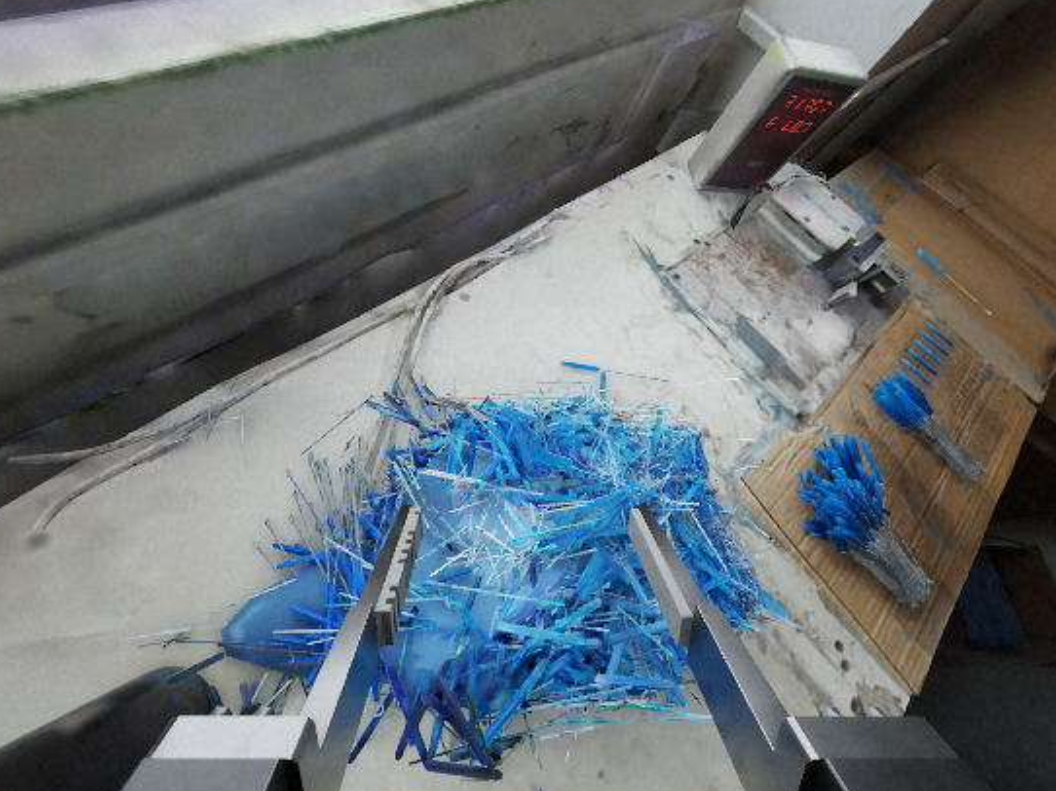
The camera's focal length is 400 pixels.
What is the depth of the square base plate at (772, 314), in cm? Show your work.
Real span ≈ 23.4 cm
Opposite edges: (729, 226), (858, 355)
Span in pixels = √((858 − 729)² + (355 − 226)²) = 182 px
Distance from the camera = focal length × real span / span in pixels = 400 × 23.4 / 182 = 51.4 cm
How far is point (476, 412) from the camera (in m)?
0.251
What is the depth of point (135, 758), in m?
0.198
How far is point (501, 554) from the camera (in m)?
0.242
